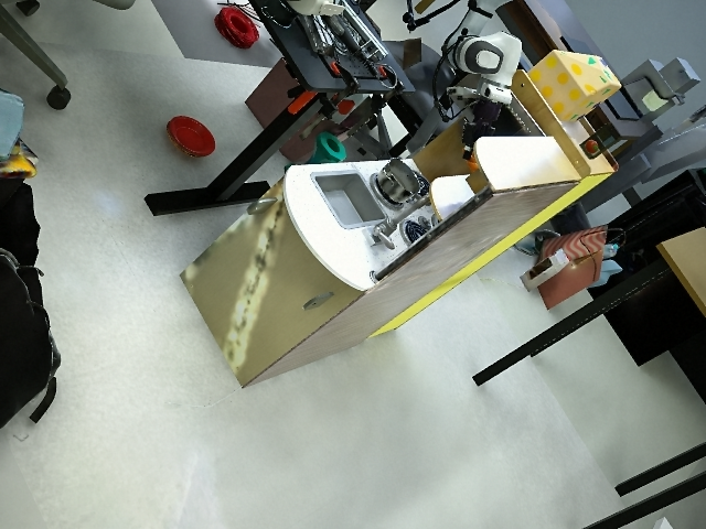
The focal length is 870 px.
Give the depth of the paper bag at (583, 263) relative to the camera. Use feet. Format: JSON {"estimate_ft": 13.9}
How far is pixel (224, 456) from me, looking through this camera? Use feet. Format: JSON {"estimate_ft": 7.7}
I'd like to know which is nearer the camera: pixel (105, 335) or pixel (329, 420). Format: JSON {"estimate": "pixel (105, 335)"}
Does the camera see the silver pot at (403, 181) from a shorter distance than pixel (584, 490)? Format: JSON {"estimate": true}
